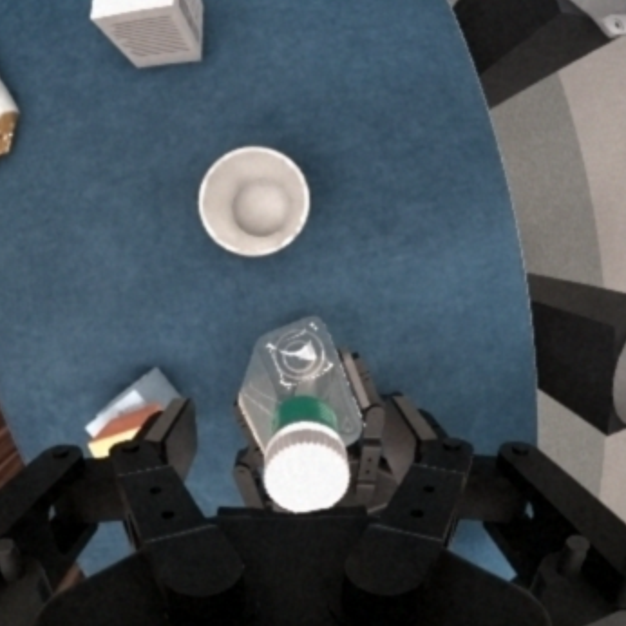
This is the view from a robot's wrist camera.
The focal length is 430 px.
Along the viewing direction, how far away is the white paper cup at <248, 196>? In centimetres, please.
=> Around 36.0cm.
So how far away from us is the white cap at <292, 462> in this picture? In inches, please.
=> Around 6.6in.
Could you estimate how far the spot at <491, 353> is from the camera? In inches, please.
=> Around 15.9in.
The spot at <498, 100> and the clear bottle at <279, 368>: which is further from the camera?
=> The spot at <498, 100>.
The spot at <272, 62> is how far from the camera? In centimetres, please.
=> Around 34.4cm.
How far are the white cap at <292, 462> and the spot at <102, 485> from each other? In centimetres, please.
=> Around 8.8cm.
